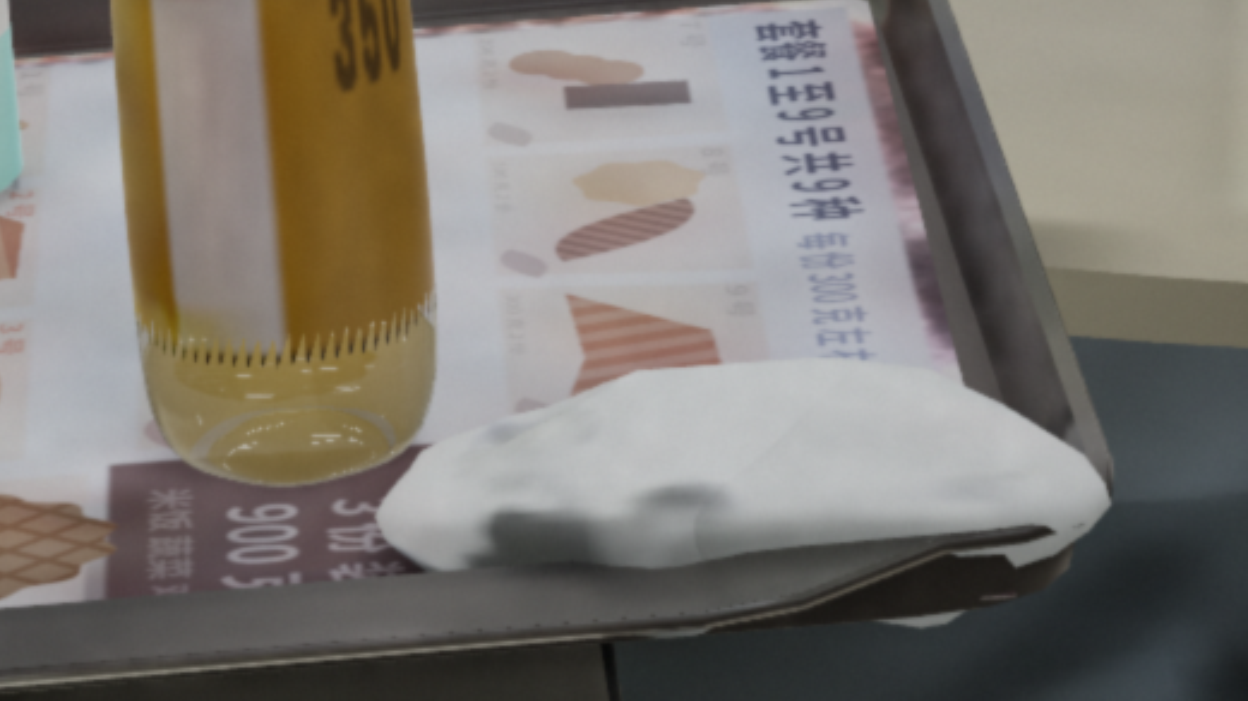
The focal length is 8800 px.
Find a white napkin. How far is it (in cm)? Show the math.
Pixel: (930, 445)
Edge pixels: (410, 466), (1086, 460)
Apparent size = sqrt((1086 - 410)^2 + (466 - 460)^2) = 676 px
Physical size ≈ 12.7 cm
Distance = focal length * physical size / apparent size = 8800 * 12.7 / 676 = 165.3 cm
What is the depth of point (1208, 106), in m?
2.861
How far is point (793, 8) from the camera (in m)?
1.937
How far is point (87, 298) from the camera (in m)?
1.783
